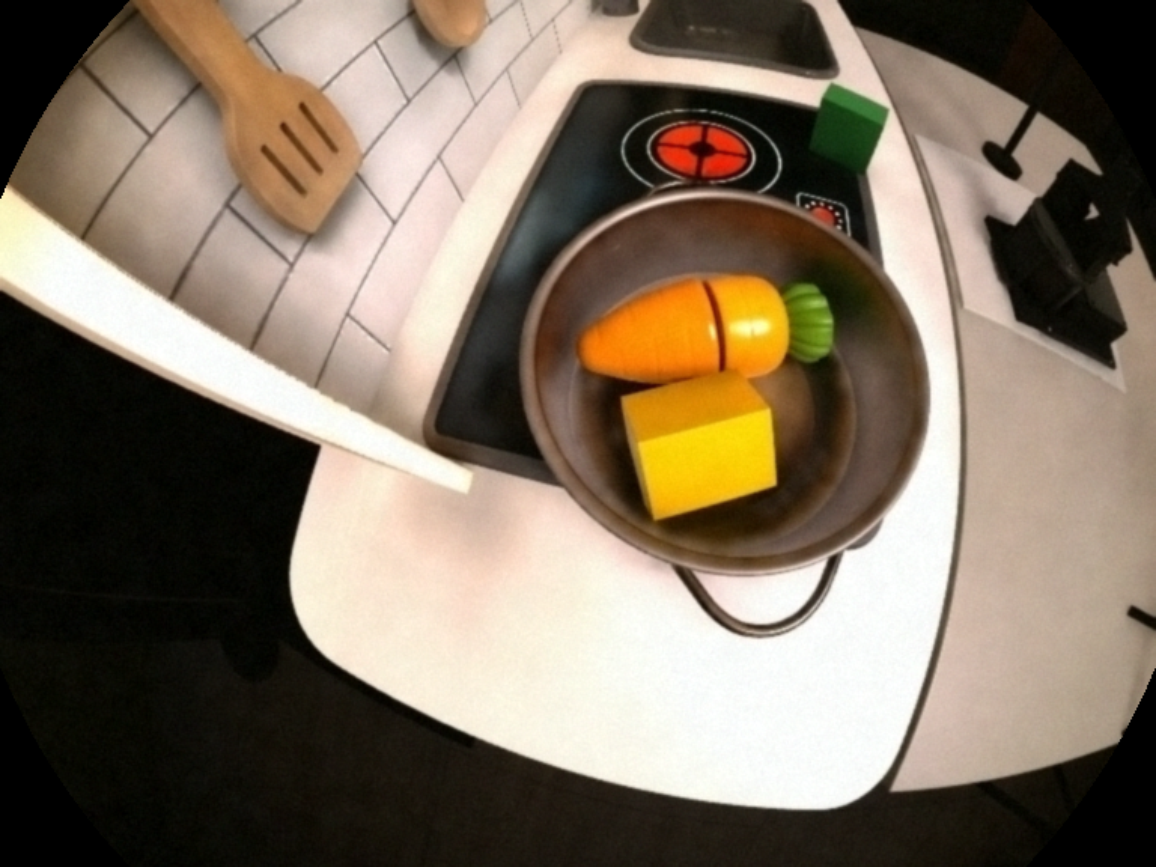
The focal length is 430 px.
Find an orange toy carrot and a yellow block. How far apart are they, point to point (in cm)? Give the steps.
Orange toy carrot: at (631, 342), depth ≈ 13.4 cm
Yellow block: at (691, 434), depth ≈ 11.5 cm
Offset across the image ≈ 3.2 cm
Depth offset = 13.4 - 11.5 = 1.9 cm
Distance = √(offset across the image² + depth offset²) = √(3.2² + 1.9²) = 3.7 cm
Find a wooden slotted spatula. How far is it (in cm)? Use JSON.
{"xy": [279, 151], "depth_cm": 8.4}
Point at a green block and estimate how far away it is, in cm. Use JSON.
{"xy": [858, 122], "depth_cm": 15.0}
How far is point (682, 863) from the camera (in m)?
0.494
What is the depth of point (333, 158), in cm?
10.4
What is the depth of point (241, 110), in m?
0.066
